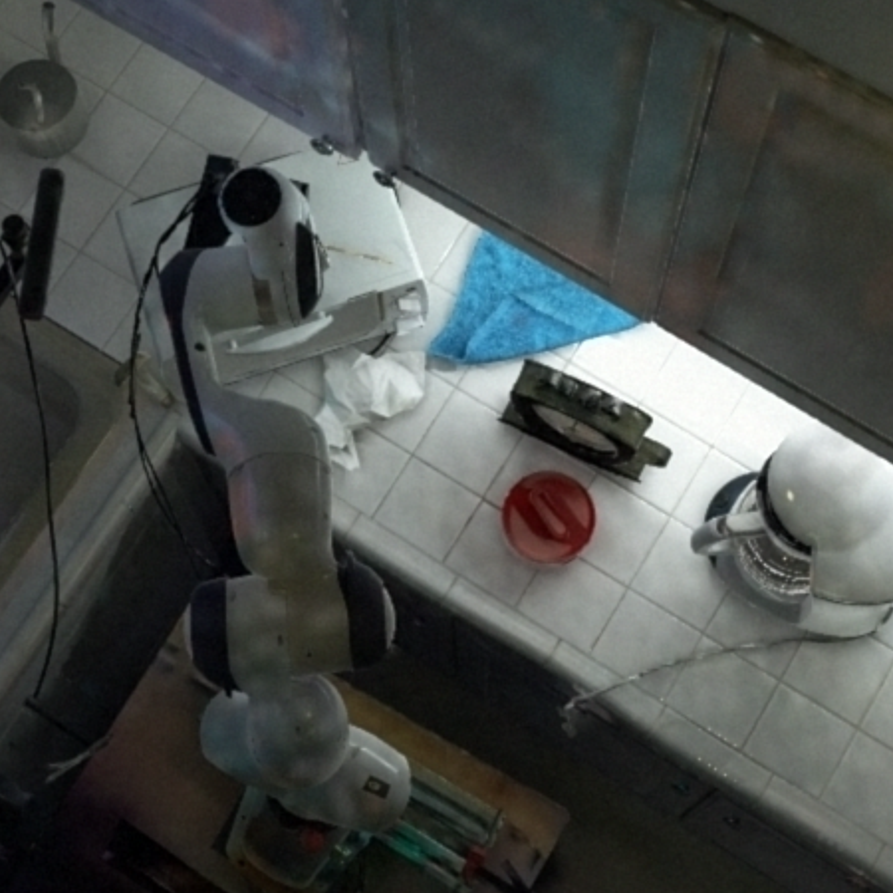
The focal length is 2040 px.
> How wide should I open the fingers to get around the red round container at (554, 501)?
0.12 meters wide.
